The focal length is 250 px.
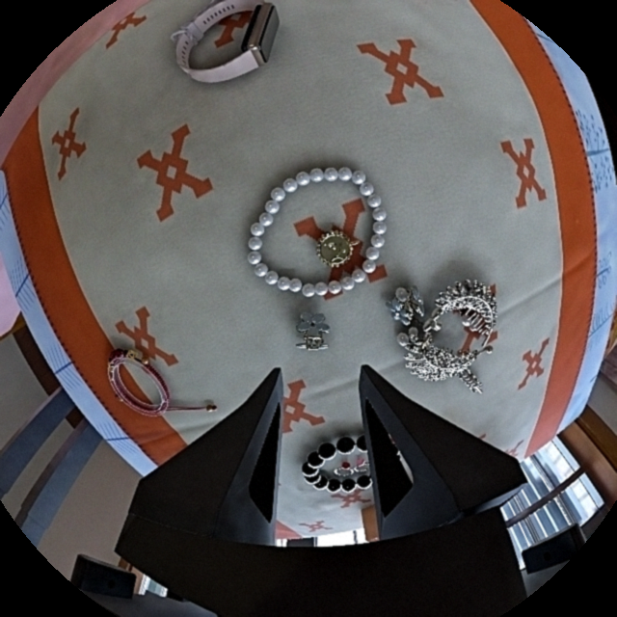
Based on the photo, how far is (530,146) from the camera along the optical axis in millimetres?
103

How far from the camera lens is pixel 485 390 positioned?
0.178m

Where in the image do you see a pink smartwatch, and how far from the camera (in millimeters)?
(256, 36), 70 millimeters

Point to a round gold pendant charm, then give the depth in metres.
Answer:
[337, 244], 0.130 metres

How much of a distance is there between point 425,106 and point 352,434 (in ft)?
0.797

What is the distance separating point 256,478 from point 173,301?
11.8 centimetres

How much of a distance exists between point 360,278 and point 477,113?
140 millimetres

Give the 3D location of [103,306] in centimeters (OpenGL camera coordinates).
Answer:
(-15.6, 0.2, -14.6)

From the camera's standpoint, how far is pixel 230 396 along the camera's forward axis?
17.3cm

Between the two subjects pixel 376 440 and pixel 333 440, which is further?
pixel 333 440

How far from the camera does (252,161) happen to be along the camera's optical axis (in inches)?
4.59

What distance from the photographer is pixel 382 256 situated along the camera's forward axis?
137 millimetres

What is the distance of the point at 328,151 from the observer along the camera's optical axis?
0.115m

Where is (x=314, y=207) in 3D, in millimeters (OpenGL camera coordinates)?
(3, 54, -127)

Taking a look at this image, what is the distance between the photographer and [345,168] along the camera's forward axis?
11.3cm

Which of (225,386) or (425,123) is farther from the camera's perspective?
(225,386)

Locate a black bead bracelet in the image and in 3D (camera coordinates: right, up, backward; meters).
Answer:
(323,452), at (0.012, -0.116, -0.179)

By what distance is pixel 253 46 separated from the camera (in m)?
0.073

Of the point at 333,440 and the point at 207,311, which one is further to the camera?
the point at 333,440

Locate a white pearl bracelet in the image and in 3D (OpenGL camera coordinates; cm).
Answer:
[381, 215], at (3.8, 4.9, -12.1)

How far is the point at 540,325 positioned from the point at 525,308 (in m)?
0.036
